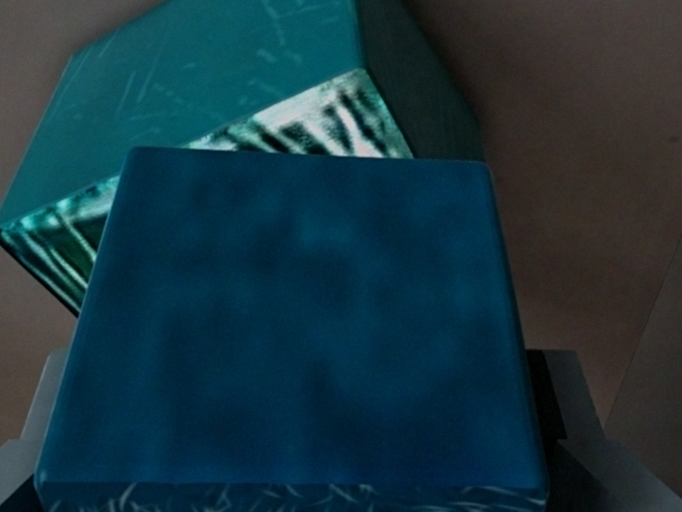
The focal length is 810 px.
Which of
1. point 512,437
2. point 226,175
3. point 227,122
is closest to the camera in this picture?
point 512,437

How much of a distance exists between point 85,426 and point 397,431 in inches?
1.28

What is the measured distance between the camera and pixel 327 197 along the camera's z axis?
0.114 metres

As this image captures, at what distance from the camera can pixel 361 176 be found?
0.118 m

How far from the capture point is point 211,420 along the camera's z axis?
3.36 inches

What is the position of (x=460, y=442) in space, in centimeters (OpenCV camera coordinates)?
(1.2, 1.9, 8.5)

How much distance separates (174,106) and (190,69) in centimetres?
1.4

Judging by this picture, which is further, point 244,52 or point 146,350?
point 244,52

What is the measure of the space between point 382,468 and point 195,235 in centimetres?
4.1

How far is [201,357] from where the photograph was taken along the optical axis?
92 mm

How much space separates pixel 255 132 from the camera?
152mm

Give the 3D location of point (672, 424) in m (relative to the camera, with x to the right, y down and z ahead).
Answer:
(0.648, 0.329, 1.620)

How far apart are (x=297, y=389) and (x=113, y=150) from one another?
3.78 inches

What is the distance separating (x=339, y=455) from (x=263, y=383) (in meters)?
0.012

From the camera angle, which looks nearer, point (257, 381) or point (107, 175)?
point (257, 381)

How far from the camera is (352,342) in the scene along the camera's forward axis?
0.094m

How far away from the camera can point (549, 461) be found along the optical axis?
11.0cm

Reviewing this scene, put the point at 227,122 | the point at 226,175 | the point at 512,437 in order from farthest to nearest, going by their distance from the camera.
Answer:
the point at 227,122, the point at 226,175, the point at 512,437

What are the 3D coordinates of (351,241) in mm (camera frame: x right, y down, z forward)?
(1, -2, 107)

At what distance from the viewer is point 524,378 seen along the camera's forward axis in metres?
0.092

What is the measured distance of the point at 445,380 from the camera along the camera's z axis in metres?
0.091

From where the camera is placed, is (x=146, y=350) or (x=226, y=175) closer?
(x=146, y=350)

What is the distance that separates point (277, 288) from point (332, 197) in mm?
20
